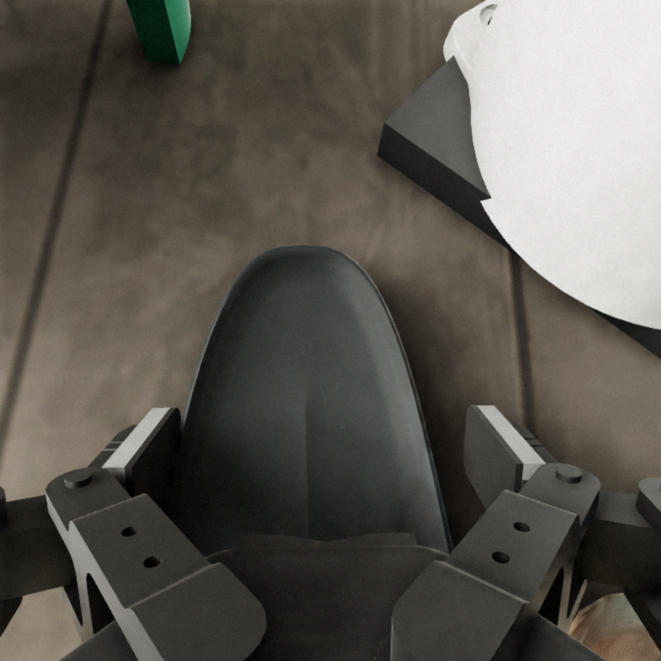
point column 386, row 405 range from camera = 144 mm.
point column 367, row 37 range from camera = 224 mm.
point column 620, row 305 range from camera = 163 mm.
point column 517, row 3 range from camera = 156 mm.
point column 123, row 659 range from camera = 61 mm.
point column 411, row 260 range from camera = 188 mm.
